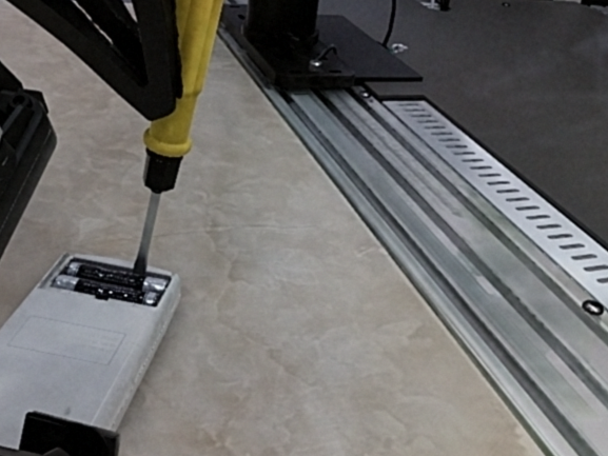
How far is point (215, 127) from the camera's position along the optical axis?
1.566 feet

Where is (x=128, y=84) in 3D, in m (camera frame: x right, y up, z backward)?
(-0.062, 0.051, -0.248)

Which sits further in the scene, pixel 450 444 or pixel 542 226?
pixel 542 226

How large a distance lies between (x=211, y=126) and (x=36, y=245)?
174 millimetres

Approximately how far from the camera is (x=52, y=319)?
10.45 inches

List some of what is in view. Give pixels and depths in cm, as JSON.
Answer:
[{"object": "yellow screwdriver", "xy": [192, 13], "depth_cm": 23.8}, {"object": "battery", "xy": [123, 292], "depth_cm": 28.9}]

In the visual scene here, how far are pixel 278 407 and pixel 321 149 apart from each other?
239 millimetres

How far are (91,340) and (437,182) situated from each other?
0.26m

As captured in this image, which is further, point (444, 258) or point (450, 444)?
point (444, 258)

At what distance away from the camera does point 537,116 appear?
1.876 feet

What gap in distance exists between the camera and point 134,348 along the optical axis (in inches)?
10.17

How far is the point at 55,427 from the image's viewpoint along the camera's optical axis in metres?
0.15

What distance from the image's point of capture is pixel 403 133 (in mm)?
514

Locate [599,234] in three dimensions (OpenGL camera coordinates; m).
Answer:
(0.177, -0.004, -0.411)

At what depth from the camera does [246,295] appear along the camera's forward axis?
32.5cm

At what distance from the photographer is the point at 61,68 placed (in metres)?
0.53

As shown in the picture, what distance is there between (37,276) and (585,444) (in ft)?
0.81
